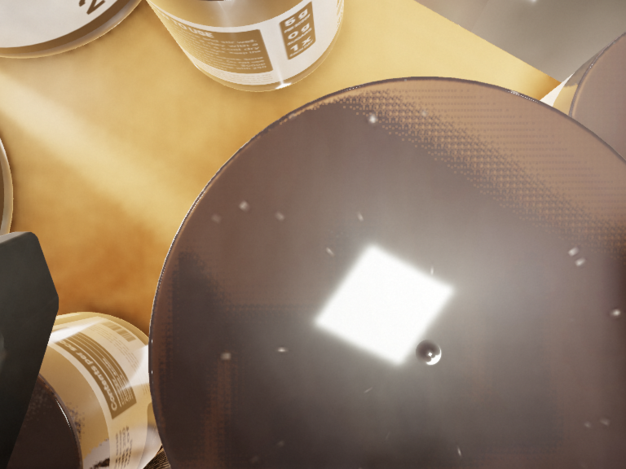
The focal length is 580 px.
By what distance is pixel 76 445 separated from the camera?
7.62 inches

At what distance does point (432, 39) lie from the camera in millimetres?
310

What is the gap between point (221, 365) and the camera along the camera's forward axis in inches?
5.00

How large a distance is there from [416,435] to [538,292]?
4.1cm

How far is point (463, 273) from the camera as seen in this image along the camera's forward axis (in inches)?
4.94

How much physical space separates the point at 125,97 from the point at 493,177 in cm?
24.4

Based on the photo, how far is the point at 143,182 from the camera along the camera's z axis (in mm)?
313

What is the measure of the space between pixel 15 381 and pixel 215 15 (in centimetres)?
16.5

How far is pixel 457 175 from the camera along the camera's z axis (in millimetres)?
127

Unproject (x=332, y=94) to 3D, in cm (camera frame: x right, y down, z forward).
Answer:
(0.5, -3.1, 12.9)

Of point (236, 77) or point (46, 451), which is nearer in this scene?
point (46, 451)

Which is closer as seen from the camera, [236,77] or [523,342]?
[523,342]

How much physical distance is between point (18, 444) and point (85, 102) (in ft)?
0.617

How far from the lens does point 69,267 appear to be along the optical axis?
0.313 meters

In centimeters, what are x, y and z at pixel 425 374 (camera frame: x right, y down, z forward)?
(2.4, 3.0, 12.5)

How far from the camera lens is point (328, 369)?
126 mm

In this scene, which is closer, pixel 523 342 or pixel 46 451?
pixel 523 342
